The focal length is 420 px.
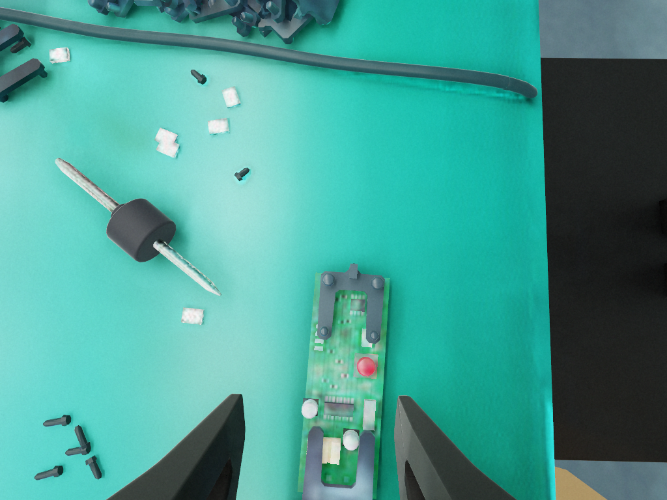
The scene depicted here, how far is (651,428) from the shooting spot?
1.922ft

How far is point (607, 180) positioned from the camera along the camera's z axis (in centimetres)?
63.1

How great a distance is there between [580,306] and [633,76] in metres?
0.373

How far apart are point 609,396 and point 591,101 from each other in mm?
444

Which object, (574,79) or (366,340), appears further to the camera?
(574,79)

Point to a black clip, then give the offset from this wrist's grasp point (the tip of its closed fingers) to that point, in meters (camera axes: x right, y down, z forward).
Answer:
(28, 67), offset (-0.111, -0.111, 0.049)

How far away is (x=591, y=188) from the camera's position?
24.78 inches

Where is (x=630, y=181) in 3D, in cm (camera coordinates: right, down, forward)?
(45.1, -10.3, 63.0)

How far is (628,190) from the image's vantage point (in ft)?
2.062

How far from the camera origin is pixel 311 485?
0.436 ft

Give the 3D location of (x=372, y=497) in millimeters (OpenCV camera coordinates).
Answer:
(13, 83, 139)

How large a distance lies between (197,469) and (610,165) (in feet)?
2.418

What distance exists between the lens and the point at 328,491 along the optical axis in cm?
13.3

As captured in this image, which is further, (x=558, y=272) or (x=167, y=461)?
(x=558, y=272)

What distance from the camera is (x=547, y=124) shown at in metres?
0.643

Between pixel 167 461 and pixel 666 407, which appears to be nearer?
pixel 167 461

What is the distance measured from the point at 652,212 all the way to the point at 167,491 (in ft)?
2.495

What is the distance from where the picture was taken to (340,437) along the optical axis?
14.1 centimetres
